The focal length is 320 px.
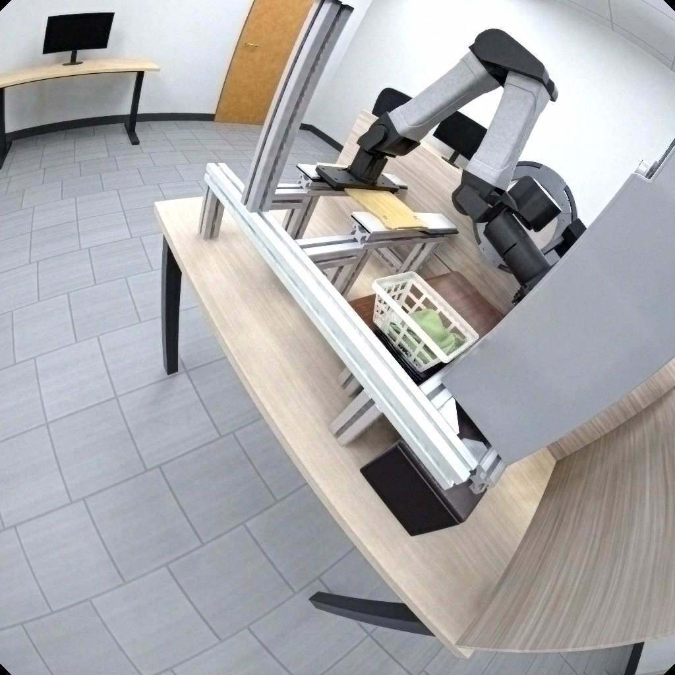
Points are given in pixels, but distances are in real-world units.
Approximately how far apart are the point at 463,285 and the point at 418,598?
62.5 cm

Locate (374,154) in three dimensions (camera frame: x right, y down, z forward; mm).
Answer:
(69, -347, 544)

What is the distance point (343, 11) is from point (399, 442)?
547 mm

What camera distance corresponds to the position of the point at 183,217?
654mm

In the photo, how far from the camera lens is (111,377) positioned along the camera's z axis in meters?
1.021

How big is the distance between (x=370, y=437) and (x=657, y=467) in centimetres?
49.8

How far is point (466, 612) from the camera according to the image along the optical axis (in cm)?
35.0

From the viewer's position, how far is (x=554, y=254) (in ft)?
1.618

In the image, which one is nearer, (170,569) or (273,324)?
(273,324)

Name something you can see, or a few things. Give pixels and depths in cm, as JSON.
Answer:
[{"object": "white basket", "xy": [410, 277], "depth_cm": 48.4}, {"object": "washing machine", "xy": [617, 302], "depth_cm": 21.9}]

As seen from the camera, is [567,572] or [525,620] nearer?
[525,620]

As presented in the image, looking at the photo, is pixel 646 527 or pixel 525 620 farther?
pixel 525 620

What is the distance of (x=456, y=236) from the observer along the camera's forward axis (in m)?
0.710

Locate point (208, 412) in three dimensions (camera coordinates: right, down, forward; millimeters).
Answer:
(-483, 280, 1125)

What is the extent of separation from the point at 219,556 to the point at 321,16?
1.278 m

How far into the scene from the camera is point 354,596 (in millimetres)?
883

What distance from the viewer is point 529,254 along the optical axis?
386mm

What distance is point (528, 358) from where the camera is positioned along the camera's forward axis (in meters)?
0.304
